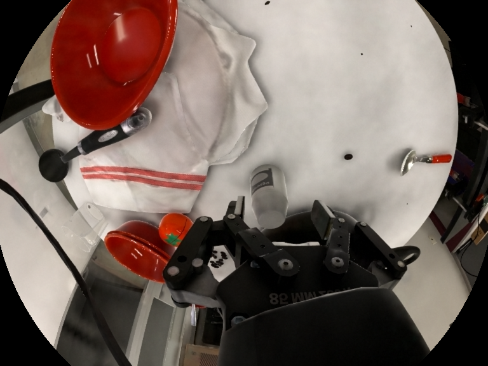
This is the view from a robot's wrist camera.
By how much, and which way, is the black serving spoon at column 59, row 163 off to the side of the gripper? Tell me briefly.
=> That's 41.5 centimetres to the left.
By how much, and which way, is the spoon at column 412, row 155 off to the side of the gripper? Tell me briefly.
=> That's 22.9 centimetres to the right.
By how much, and which way, is the clear measuring cup at column 84, row 225 off to the side of the gripper? Tell me briefly.
=> That's 35.2 centimetres to the left.
By how much, and which way, is the point at column 175, row 197 off to the side of the gripper? Tell me briefly.
=> That's 13.6 centimetres to the left.
By how much, and which way, is the point at column 129, row 187 off to the side of the gripper? Tell me briefly.
=> That's 21.6 centimetres to the left.
By how much, and which way, is the point at column 201, row 211 off to the side of the gripper? Tell me briefly.
=> That's 10.4 centimetres to the left.
wrist camera: gripper needs up or down to point at the black serving spoon at column 59, row 163? Tell me briefly.
=> Up.
